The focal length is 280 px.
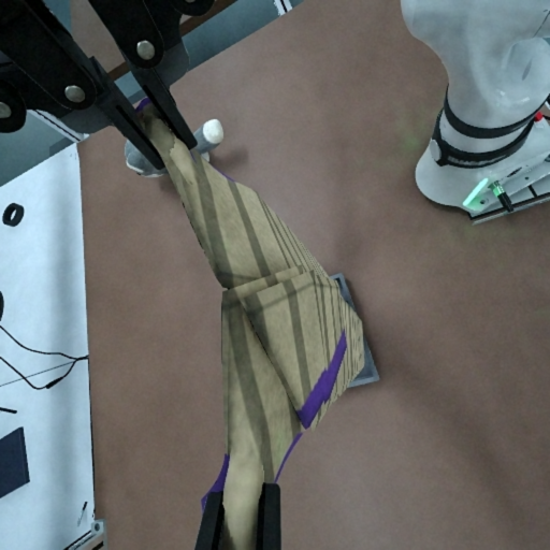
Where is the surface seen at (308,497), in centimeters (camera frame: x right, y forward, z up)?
(6.4, 52.9, -42.4)

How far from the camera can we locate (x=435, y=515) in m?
0.463

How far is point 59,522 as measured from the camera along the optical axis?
704 mm

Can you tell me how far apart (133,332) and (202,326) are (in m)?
0.214

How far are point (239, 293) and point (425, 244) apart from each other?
55.3 centimetres

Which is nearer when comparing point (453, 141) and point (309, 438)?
point (453, 141)

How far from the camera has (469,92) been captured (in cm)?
32.7

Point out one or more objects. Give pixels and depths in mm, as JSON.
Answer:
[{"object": "shirt", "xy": [284, 289], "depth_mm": 123}]

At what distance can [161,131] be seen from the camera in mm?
108

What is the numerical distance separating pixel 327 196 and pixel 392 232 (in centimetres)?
17.0

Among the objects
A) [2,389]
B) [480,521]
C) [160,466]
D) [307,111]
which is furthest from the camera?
[2,389]

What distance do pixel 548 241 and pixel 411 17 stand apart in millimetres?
453

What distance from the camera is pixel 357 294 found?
579 millimetres

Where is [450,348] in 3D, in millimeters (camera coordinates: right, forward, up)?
(319, 505, -134)

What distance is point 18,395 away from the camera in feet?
2.773

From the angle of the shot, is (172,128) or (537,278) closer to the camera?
(172,128)

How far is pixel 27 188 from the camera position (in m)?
1.065

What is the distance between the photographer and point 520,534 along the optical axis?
0.425m
